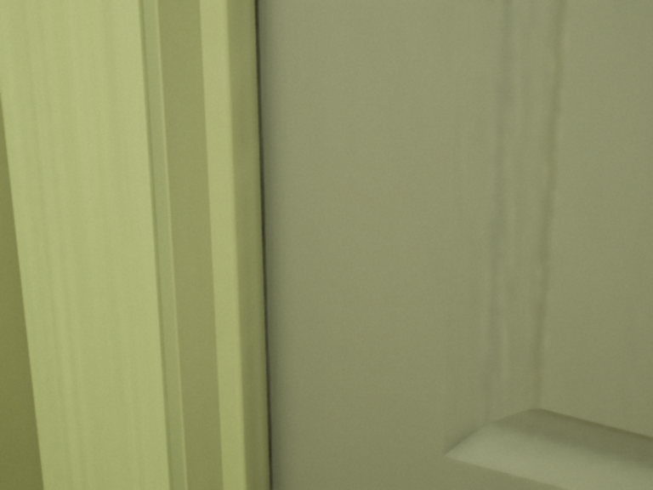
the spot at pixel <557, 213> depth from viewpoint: 1096 millimetres
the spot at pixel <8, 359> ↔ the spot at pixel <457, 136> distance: 254 millimetres
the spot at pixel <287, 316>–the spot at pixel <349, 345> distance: 34 millimetres
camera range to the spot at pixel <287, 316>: 1199 millimetres
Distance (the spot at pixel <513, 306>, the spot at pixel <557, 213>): 71 millimetres
